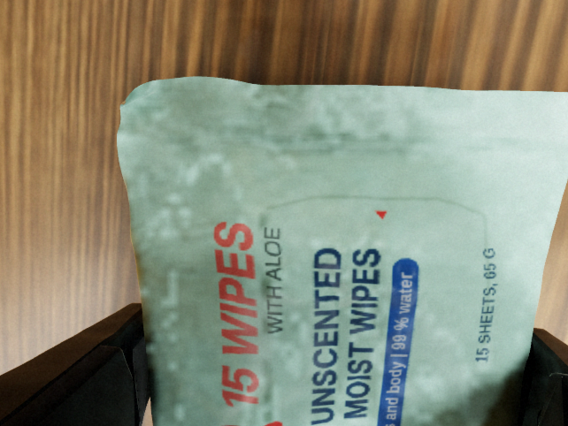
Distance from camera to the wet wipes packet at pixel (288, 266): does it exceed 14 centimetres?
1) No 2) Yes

1

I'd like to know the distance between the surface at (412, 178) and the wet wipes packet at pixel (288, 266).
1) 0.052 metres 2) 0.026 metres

2

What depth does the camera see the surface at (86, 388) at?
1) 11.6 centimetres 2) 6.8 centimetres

2

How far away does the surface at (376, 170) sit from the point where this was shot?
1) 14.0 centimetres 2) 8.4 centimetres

2

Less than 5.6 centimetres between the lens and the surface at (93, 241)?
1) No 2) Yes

1

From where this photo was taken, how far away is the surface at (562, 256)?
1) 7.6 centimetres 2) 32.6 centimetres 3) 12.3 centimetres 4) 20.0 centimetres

3

